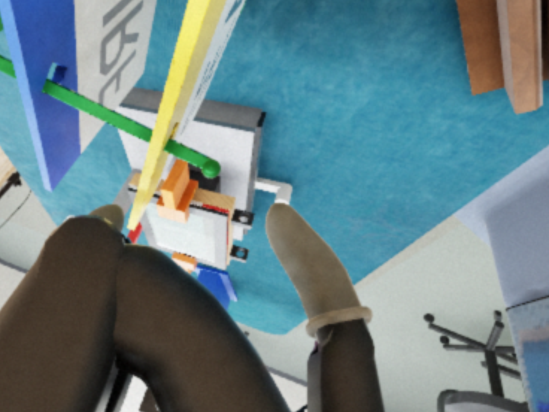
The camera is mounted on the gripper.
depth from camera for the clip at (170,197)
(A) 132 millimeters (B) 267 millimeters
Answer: B
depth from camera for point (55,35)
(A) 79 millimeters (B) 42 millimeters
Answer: A
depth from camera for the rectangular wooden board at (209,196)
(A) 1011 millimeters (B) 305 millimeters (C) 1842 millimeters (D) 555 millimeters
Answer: B
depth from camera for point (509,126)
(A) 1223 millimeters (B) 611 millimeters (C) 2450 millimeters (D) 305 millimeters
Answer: D
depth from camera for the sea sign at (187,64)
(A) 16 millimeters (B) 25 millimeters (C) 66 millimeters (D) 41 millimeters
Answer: C
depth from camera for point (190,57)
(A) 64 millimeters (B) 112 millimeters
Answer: A
